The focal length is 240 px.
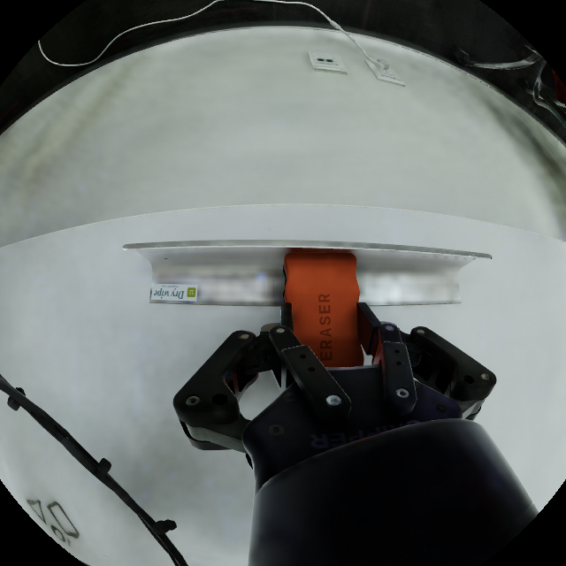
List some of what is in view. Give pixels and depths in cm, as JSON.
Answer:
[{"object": "metal marker tray", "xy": [194, 279], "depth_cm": 19.9}]

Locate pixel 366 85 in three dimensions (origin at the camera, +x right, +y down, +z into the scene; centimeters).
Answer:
(16.7, -39.5, 33.7)

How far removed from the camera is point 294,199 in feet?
0.836

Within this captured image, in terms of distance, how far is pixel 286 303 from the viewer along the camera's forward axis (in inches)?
6.36

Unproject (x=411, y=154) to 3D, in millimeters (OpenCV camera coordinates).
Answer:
(195, -195, 286)

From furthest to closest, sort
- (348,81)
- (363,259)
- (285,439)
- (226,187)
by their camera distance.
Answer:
(348,81), (226,187), (363,259), (285,439)

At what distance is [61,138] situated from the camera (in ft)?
0.991

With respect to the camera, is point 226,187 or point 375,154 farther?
point 375,154

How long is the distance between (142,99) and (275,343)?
0.530m

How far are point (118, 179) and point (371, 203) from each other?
13.66 inches

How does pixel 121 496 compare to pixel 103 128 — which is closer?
pixel 121 496

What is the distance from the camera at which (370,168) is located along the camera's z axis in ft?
0.894

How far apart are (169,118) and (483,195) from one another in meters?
0.539

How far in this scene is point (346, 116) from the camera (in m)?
0.301

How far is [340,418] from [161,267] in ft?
0.635

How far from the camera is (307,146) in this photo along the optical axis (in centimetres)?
27.8

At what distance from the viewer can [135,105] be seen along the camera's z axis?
313 mm

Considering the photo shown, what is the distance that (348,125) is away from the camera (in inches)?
11.61
